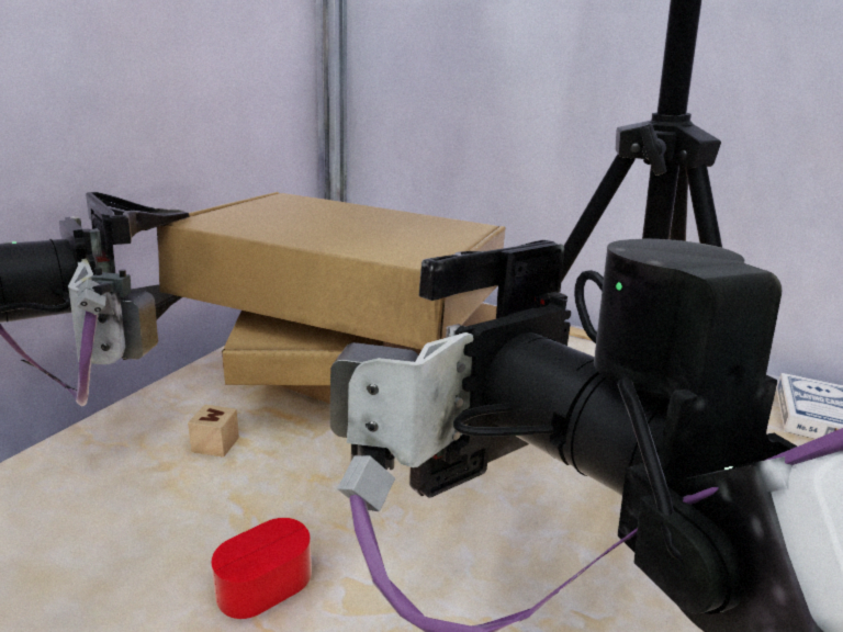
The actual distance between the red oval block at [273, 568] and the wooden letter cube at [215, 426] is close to 169 mm.
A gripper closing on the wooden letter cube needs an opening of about 45 mm.
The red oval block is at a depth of 388 mm.
